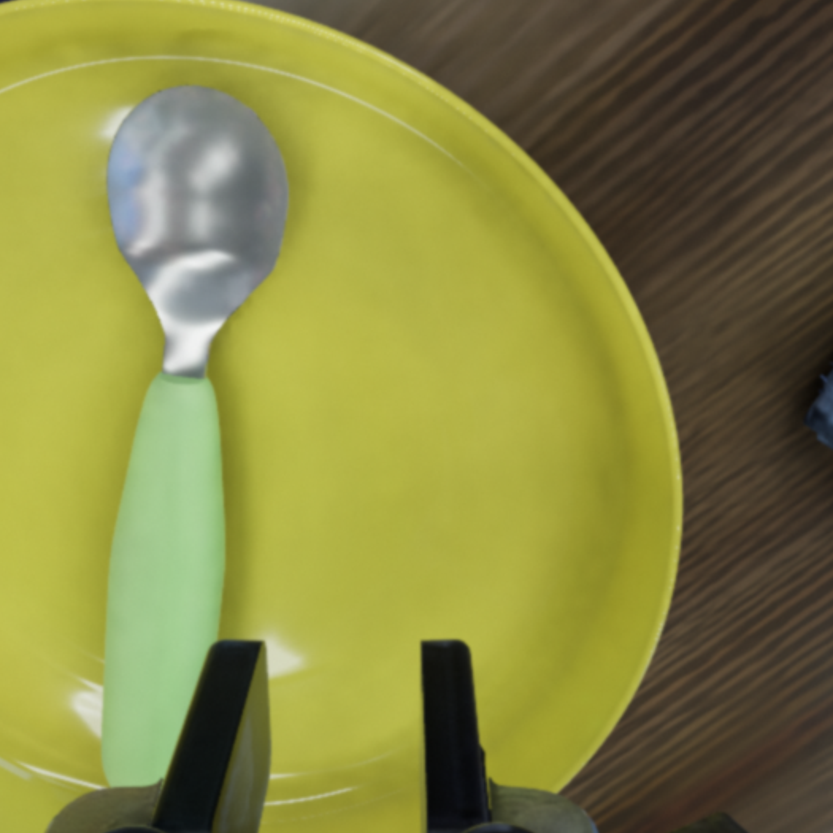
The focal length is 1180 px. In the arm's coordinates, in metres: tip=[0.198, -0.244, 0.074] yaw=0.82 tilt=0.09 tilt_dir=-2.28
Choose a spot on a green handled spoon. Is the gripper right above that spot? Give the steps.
Green handled spoon: at (194, 232)
Where the gripper would land: (395, 476)
Error right in the picture ≈ -0.036 m
Error up in the picture ≈ 0.049 m
Picture right, in the arm's axes = (cos(yaw), sin(yaw)) = (cos(0.82), sin(0.82)) = (0.682, 0.731)
Picture up, in the arm's axes = (-sin(yaw), cos(yaw)) = (-0.731, 0.682)
Move = error right × picture right + error up × picture up = -0.036 × (0.682, 0.731) + 0.049 × (-0.731, 0.682) = (-0.060, 0.007) m
Goal = tip + move = (0.198, -0.244) + (-0.060, 0.007) = (0.138, -0.237) m
Distance to move = √((-0.060)² + 0.007²) = 0.060 m
Lined up (within 0.02 m)? 0.060 ≥ 0.02, so no
